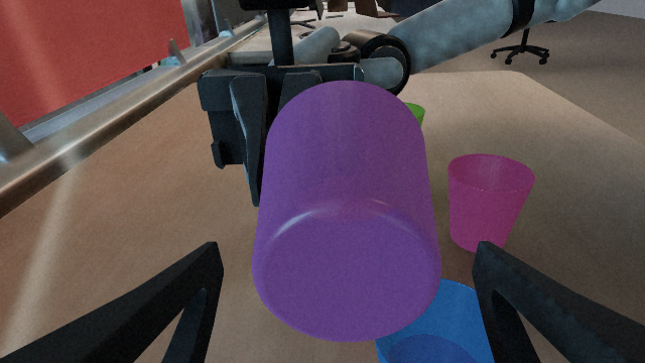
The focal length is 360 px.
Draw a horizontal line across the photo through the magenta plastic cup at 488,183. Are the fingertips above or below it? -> below
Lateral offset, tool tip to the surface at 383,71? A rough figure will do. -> right: 0.04 meters
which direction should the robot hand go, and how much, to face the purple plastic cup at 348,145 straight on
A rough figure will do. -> right: 0.00 meters and up: 0.03 meters
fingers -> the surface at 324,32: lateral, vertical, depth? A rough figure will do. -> left: 0.02 meters, up: 0.03 meters and forward: 0.23 meters
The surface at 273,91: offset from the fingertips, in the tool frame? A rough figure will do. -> left: 0.04 meters, up: 0.02 meters and forward: 0.11 meters
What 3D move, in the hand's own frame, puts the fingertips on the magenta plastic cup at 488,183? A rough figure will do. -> right: 0.16 meters, down: 0.13 meters and forward: 0.25 meters
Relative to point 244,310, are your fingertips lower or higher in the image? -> higher
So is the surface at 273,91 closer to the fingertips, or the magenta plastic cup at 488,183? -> the surface at 273,91
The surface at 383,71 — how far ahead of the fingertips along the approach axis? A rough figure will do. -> about 0.23 meters
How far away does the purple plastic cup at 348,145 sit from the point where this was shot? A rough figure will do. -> about 0.11 meters
